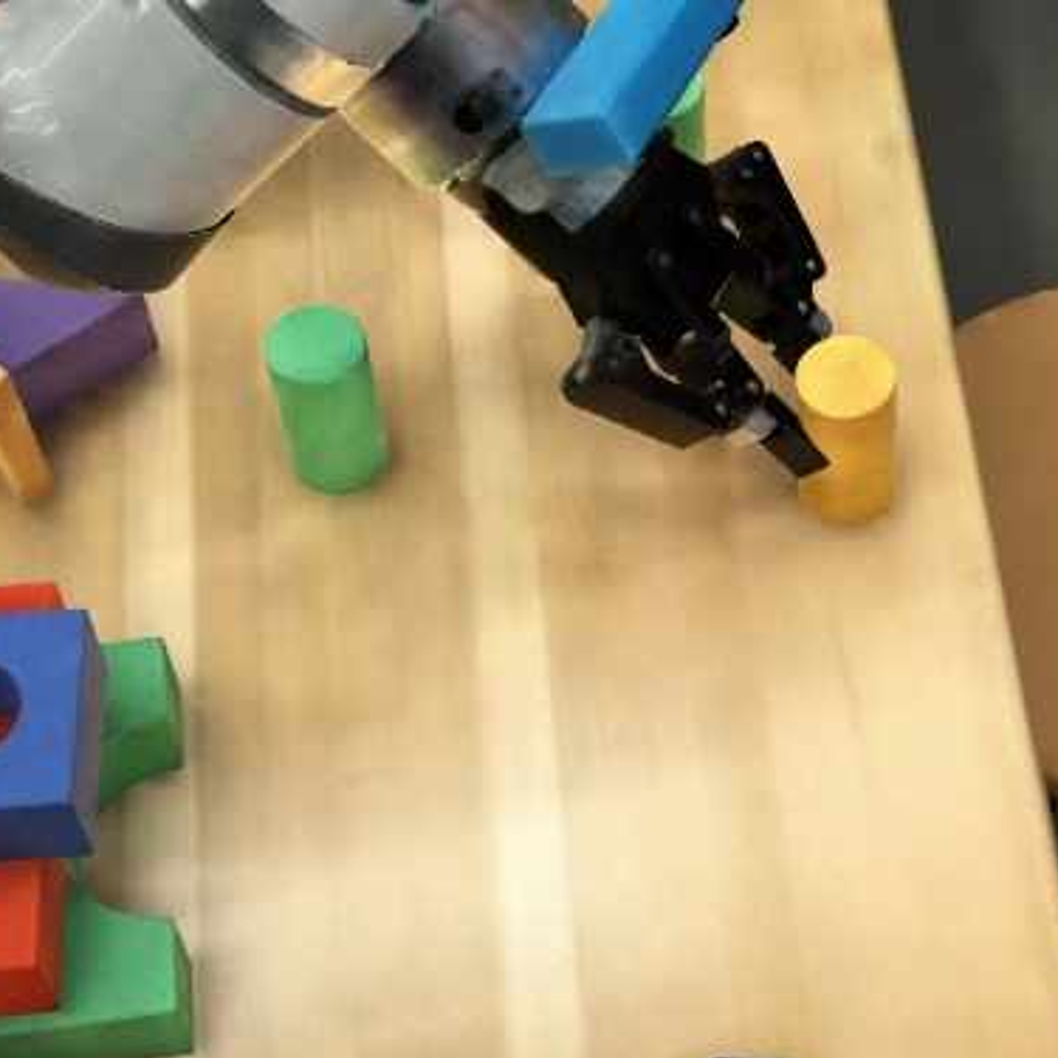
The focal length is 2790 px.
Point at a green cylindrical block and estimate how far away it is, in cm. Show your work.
Position in the image: (339, 410)
Opposite edges: (279, 410), (375, 391)
Size in pixels = √((375 − 279)² + (410 − 391)²) = 98 px
Real size ≈ 3.6 cm
Distance from the camera = focal length × real size ÷ size in pixels = 2790 × 3.6 ÷ 98 = 102.5 cm
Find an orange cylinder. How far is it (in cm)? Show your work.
Position in the image: (859, 407)
Opposite edges: (804, 431), (897, 431)
Size in pixels = 897 − 804 = 93 px
Real size ≈ 3.6 cm
Distance from the camera = focal length × real size ÷ size in pixels = 2790 × 3.6 ÷ 93 = 108.0 cm
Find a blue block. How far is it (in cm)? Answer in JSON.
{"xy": [35, 684], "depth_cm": 91.8}
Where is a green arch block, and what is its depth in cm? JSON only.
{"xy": [114, 969], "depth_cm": 94.1}
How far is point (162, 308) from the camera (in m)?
1.15
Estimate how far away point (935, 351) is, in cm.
113.5
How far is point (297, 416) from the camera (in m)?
1.05
